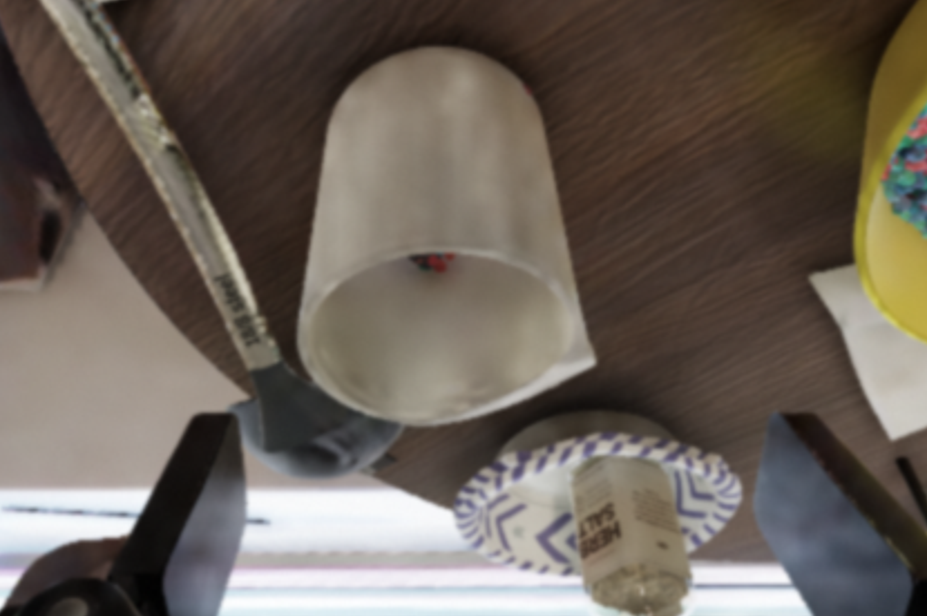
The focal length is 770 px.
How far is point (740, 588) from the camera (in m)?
0.963
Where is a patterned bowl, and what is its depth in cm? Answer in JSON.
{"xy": [530, 530], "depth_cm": 46.0}
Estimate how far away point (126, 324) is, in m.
1.018
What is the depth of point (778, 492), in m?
0.120
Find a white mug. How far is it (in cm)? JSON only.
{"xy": [392, 184], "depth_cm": 20.5}
